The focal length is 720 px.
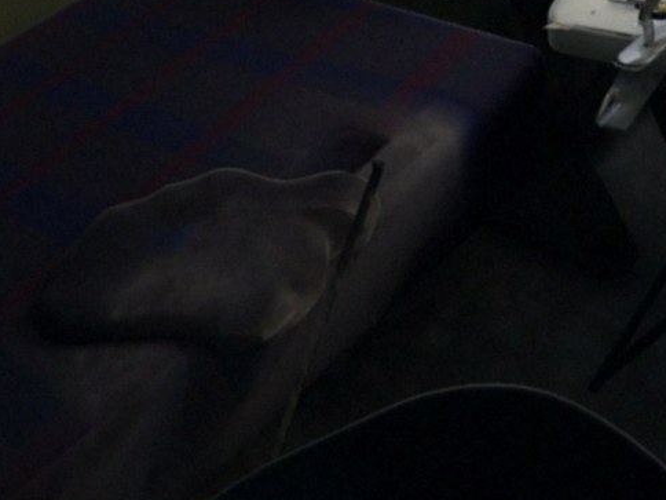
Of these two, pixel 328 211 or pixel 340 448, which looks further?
pixel 328 211

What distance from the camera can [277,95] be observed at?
1195 mm

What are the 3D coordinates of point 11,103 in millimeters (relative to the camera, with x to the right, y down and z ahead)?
(-638, -289, 1363)

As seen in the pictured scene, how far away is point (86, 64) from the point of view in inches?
55.73

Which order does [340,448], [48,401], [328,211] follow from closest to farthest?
[340,448], [48,401], [328,211]

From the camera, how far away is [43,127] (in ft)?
4.189

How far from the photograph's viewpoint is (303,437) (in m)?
1.279

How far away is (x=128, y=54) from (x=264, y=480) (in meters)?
0.995

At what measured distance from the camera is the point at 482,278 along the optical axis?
1.449 metres

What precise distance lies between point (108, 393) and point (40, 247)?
1.048ft

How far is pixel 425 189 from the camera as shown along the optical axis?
41.87 inches

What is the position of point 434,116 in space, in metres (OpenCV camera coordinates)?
(0.148, -0.200, 1.073)

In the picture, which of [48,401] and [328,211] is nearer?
[48,401]

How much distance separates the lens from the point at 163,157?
1.136 m

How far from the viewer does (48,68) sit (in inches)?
56.56

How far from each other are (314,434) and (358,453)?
0.592 metres

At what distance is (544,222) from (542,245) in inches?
2.49
